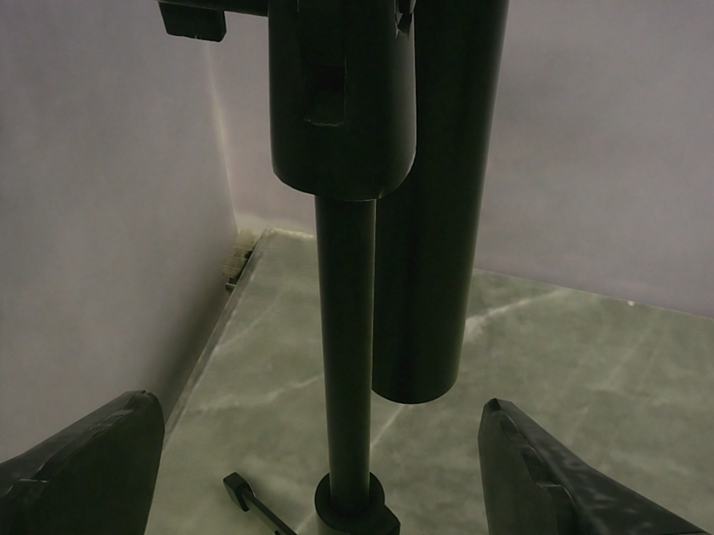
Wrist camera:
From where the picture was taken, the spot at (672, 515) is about 3.5 inches away.
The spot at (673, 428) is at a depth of 16.0 inches.
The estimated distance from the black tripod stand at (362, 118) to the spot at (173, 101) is 12.9 inches.
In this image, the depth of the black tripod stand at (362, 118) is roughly 4.2 inches.
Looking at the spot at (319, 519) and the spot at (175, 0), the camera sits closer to the spot at (175, 0).
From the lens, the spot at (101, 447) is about 4.6 inches away.
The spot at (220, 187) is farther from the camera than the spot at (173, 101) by 3.1 inches.
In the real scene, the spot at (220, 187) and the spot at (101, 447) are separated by 15.2 inches, point to point.
